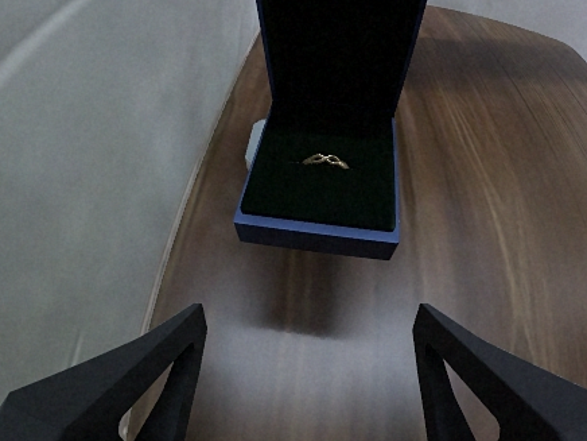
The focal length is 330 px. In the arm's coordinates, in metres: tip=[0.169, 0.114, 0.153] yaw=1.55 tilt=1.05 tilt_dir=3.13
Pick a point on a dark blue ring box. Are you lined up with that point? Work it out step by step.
Dark blue ring box: at (315, 66)
Spot straight below the gripper: (308, 352)
Offset right in the picture: about -0.001 m
Offset up in the picture: about 0.097 m
Picture right, in the arm's axes = (cos(yaw), sin(yaw)) = (cos(1.55), sin(1.55)) = (0.021, 1.000)
Picture up, in the arm's axes = (-sin(yaw), cos(yaw)) = (-1.000, 0.021)
Move = offset right * picture right + offset up * picture up = -0.001 * (0.021, 1.000) + 0.097 * (-1.000, 0.021) = (-0.097, 0.001) m
Goal = tip + move = (0.169, 0.114) + (-0.097, 0.001) = (0.072, 0.115) m
Distance to move = sqrt((-0.097)^2 + 0.001^2) = 0.097 m
Lined up (within 0.02 m)? 0.097 >= 0.02, so no
